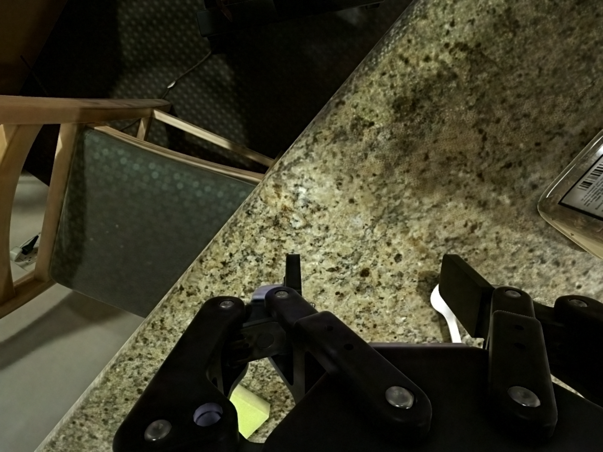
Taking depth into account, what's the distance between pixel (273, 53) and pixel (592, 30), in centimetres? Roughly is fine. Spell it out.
One hundred five centimetres

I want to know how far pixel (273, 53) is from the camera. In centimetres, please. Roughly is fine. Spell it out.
One hundred nineteen centimetres

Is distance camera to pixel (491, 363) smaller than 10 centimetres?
Yep

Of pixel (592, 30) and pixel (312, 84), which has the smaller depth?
Pixel (592, 30)

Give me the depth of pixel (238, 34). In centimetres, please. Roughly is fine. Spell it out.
One hundred eighteen centimetres

